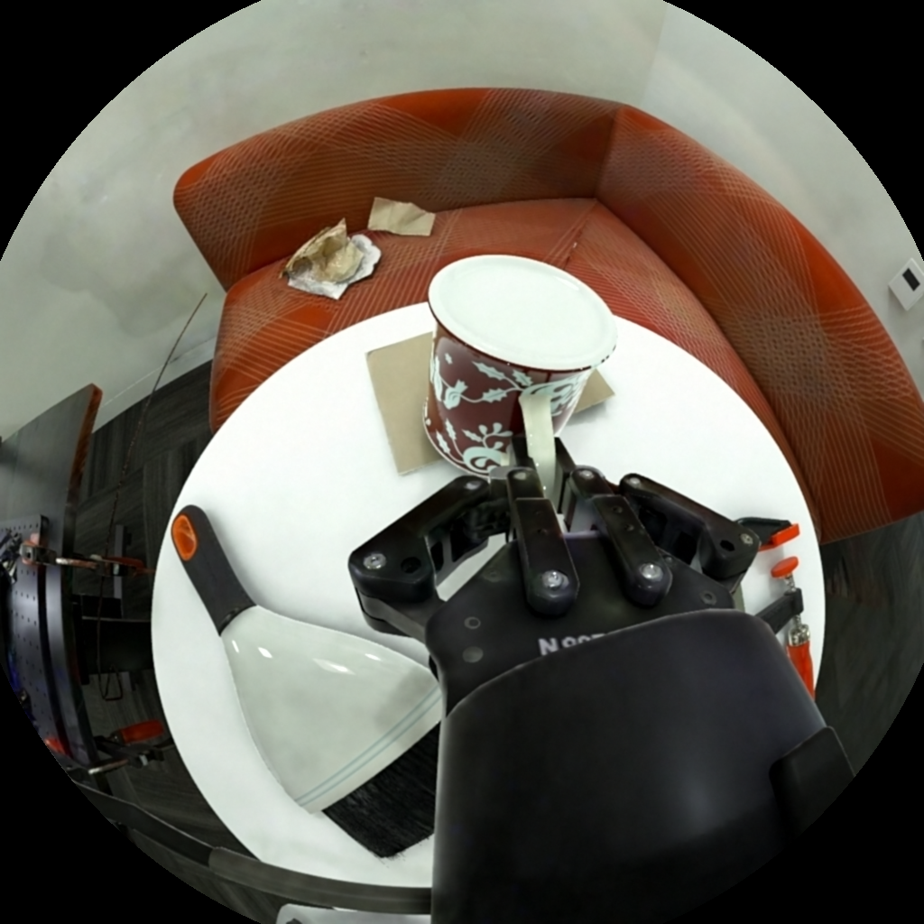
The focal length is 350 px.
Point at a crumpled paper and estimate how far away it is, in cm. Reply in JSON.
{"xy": [343, 261], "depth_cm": 65.7}
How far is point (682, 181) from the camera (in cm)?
52.0
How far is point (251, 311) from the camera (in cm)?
65.1
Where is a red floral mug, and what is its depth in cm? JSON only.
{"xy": [550, 330], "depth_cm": 14.0}
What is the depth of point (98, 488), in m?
0.95
